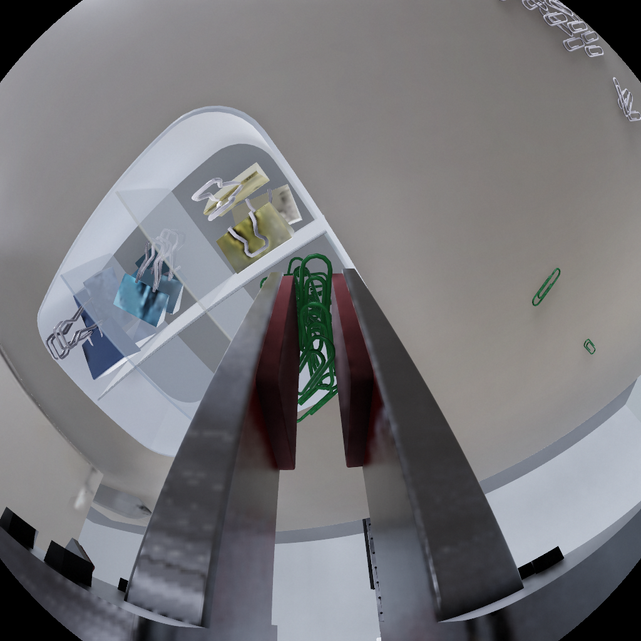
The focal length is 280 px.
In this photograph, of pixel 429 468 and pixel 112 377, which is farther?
pixel 112 377

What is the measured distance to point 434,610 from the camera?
0.033 feet

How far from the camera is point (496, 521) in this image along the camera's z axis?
0.049 feet

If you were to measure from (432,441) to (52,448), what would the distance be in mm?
361

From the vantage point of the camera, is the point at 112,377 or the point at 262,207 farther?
the point at 112,377

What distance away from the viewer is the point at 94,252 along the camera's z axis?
9.3cm

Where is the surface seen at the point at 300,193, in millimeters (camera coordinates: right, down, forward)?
(-8, -52, 104)

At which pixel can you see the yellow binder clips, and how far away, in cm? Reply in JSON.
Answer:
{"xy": [225, 198], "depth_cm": 8.8}

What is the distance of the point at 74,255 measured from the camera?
0.076 meters

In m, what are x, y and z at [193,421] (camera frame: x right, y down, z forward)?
(-0.014, 0.011, 0.027)

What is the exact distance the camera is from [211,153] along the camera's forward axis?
0.310 feet

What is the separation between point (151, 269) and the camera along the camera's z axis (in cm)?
10.7

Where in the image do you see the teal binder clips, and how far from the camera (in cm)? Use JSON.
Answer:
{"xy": [130, 298], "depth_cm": 9.6}

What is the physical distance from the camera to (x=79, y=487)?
0.186 metres

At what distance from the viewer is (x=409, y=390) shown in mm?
31

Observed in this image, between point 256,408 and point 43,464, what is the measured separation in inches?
13.25

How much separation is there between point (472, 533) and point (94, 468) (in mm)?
391

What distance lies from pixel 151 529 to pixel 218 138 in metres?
0.116

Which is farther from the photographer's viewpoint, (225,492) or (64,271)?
(64,271)
